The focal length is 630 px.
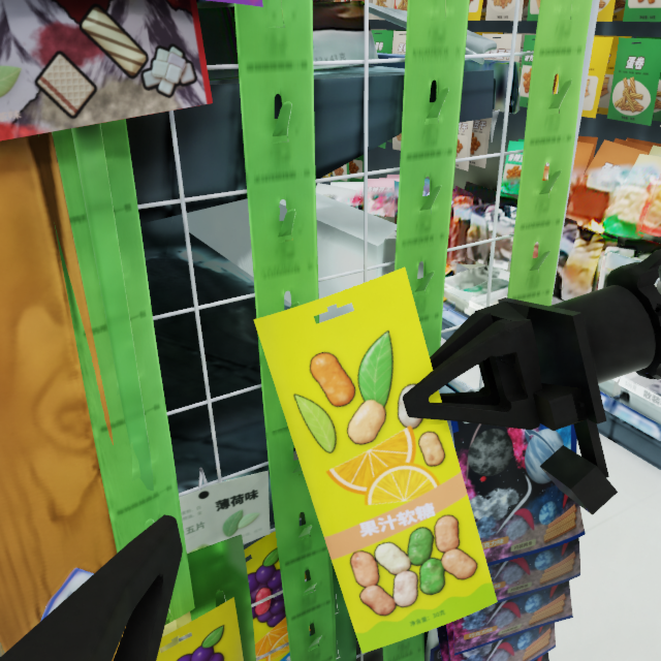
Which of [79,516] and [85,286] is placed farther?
[79,516]

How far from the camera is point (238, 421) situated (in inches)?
21.61

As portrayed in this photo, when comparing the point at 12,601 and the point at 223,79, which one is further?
the point at 223,79

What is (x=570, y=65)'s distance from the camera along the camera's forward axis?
0.454m

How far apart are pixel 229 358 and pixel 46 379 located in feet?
1.033

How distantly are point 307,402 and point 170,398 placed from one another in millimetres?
236

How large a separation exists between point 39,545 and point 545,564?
460 millimetres

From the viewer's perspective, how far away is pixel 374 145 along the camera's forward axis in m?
0.421

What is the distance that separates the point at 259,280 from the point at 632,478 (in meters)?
1.937

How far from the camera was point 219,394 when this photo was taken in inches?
23.20

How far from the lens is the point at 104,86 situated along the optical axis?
10.88 inches

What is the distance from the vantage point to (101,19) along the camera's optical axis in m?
0.266

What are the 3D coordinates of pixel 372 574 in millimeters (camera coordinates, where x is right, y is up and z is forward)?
(27, -157, 406)

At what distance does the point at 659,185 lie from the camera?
1.916 m

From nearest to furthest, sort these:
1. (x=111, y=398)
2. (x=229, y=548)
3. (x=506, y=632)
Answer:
1. (x=111, y=398)
2. (x=229, y=548)
3. (x=506, y=632)

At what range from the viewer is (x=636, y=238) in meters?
2.081

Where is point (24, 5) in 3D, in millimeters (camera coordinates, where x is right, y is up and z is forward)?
(-121, 128, 249)
